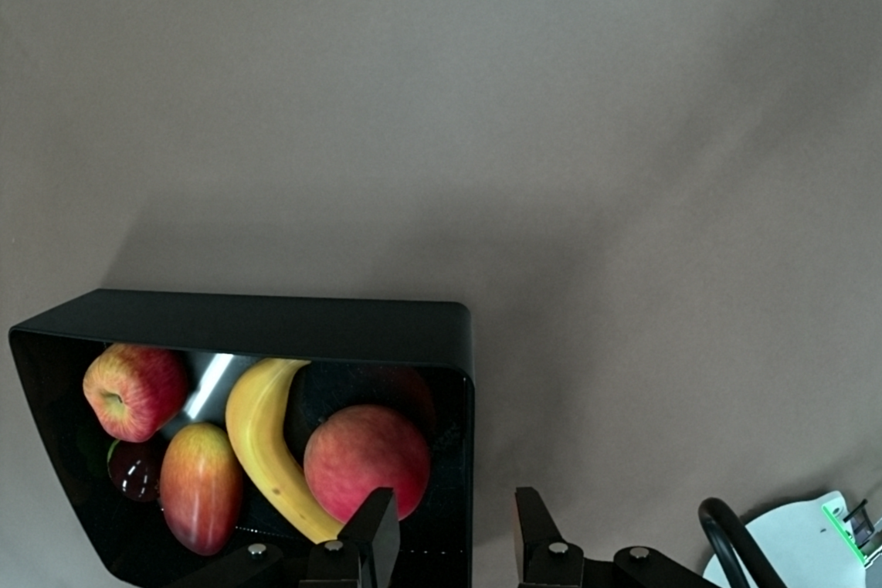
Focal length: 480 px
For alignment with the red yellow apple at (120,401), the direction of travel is left.
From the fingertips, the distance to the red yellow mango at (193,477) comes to 245 millimetres.
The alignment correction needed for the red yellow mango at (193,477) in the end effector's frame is 196 millimetres left and 58 millimetres down.
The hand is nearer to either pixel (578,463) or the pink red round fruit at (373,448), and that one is the pink red round fruit at (373,448).
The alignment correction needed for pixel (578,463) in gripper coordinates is 82 millimetres right and 57 millimetres down.
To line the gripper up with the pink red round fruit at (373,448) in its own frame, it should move 54 millimetres left and 17 millimetres down.
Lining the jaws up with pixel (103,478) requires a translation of 311 millimetres left and 84 millimetres down.
